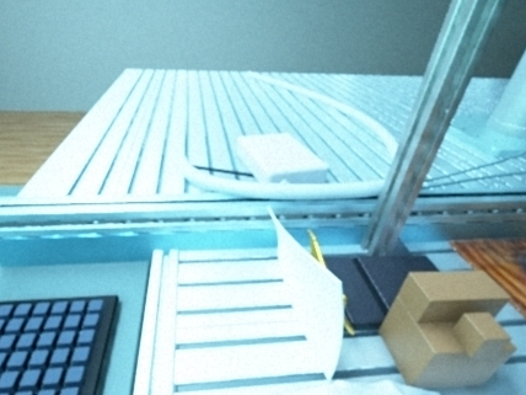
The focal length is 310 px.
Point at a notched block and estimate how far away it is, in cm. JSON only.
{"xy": [439, 310], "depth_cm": 26.5}
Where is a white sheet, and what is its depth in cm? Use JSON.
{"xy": [311, 286], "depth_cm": 28.0}
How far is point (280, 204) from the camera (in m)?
0.403
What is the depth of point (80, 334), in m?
0.311
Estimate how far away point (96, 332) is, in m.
0.318
